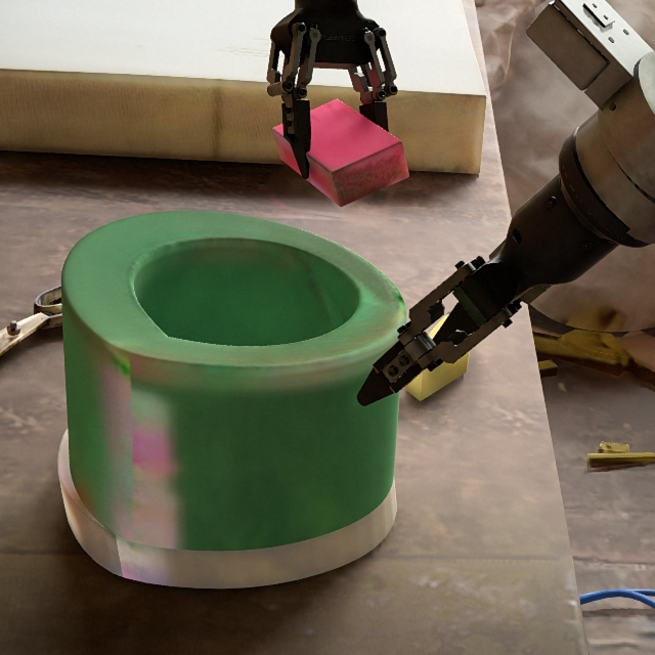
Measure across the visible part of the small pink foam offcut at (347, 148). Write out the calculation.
Real span ≈ 6.6 cm
Edges: (310, 165), (386, 131)
Span in the image = √((386 - 310)² + (165 - 131)²) = 83 px
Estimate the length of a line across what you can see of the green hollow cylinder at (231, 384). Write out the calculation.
Real span ≈ 27.2 cm
Edges: (227, 588), (236, 213)
Span in the image = √((236 - 227)² + (588 - 213)²) = 375 px
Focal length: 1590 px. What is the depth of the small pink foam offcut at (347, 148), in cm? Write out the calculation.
Depth = focal length × real span / span in the image = 1590 × 6.6 / 83 = 126.4 cm
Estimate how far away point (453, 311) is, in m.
0.94
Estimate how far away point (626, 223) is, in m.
0.79
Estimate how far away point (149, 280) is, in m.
1.10
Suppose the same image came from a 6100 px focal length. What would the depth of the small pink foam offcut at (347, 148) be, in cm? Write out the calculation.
Depth = focal length × real span / span in the image = 6100 × 6.6 / 83 = 485.1 cm
